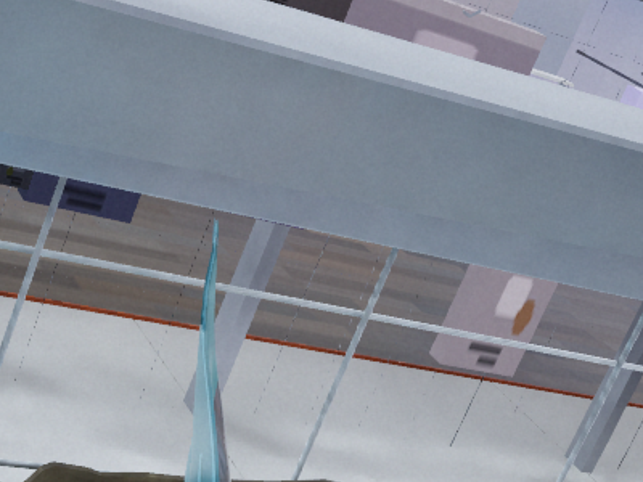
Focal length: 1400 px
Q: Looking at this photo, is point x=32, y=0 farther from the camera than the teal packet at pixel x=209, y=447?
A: Yes.
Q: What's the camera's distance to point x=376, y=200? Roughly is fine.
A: About 0.38 m.
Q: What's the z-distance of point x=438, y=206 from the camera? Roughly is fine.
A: About 0.39 m.
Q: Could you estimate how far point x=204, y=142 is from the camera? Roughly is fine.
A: About 0.35 m.
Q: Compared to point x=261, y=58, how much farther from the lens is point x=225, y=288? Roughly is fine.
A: About 0.07 m.
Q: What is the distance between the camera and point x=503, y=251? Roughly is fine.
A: About 0.44 m.
